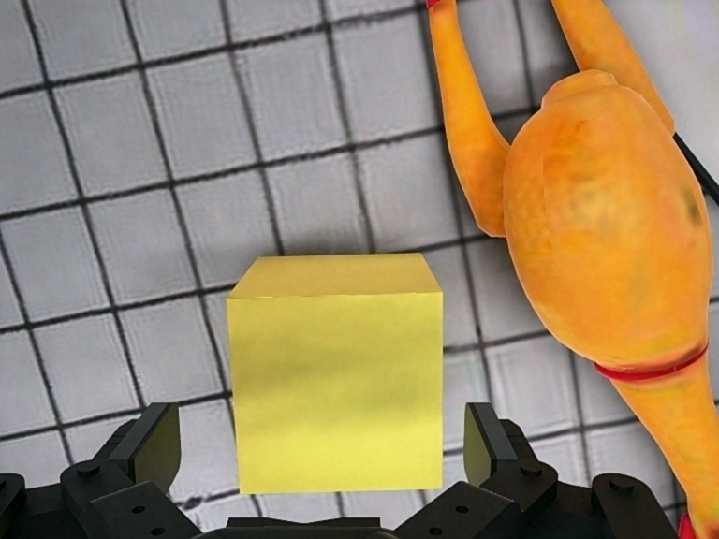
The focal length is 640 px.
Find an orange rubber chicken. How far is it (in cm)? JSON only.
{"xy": [628, 312], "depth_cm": 22.1}
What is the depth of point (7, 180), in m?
0.27
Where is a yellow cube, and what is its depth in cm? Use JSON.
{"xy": [344, 404], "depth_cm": 21.5}
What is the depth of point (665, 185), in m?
0.21
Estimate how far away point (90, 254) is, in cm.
27.7
